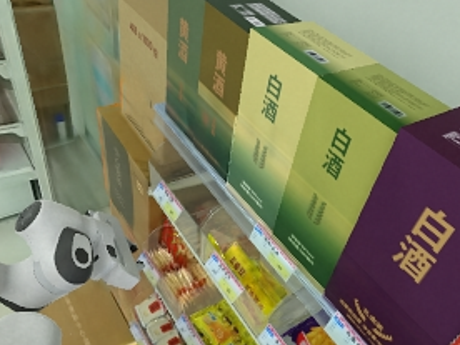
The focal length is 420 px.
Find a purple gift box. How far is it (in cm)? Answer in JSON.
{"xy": [397, 262], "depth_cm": 47.3}
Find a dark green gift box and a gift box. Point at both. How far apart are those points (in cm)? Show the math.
Dark green gift box: pixel (185, 32), depth ≈ 71.1 cm
Gift box: pixel (287, 65), depth ≈ 52.8 cm
Difference in the image plane ≈ 19.7 cm
Depth difference = 71.1 − 52.8 = 18.3 cm
Total distance = √(difference in the image plane² + depth difference²) = √(19.7² + 18.3²) = 26.9 cm
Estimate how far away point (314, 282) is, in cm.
62.7
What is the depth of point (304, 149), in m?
0.550
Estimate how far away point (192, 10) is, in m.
0.673
